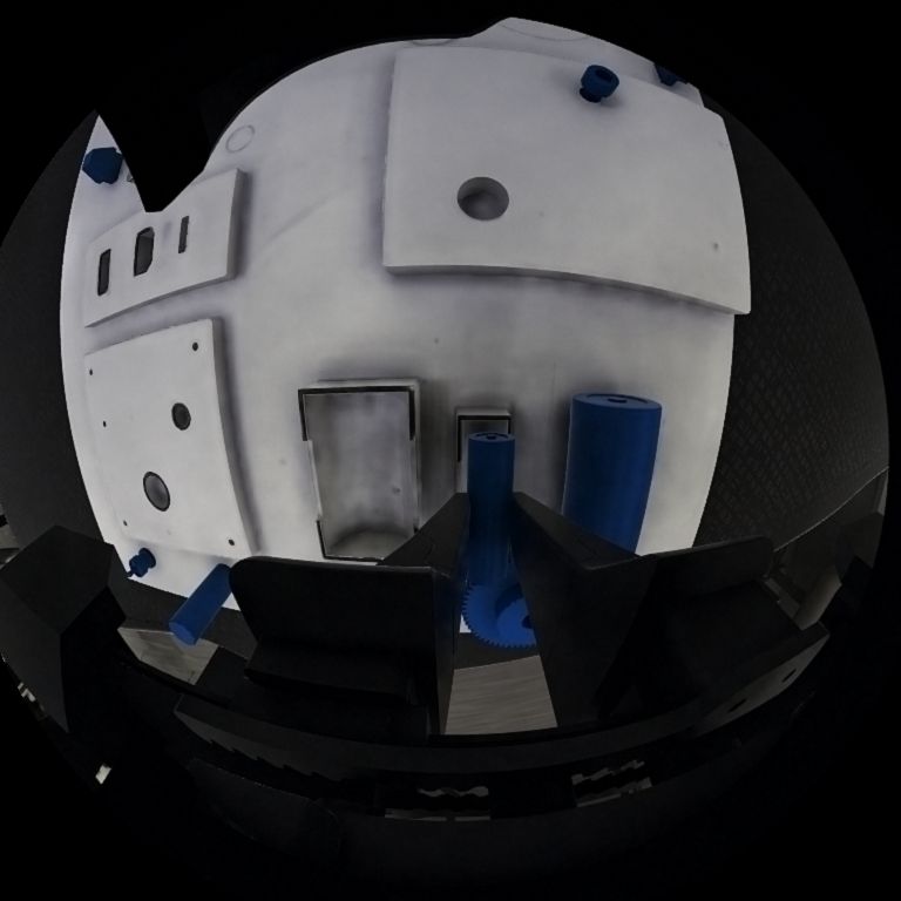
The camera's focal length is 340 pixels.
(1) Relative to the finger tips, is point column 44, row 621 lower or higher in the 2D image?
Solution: In the 2D image, point column 44, row 621 appears lower than the finger tips.
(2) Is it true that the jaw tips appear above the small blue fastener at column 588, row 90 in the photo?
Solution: No.
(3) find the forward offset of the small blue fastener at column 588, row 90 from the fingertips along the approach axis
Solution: Close to 8 mm.
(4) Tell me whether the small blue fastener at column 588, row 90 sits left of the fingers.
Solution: No.
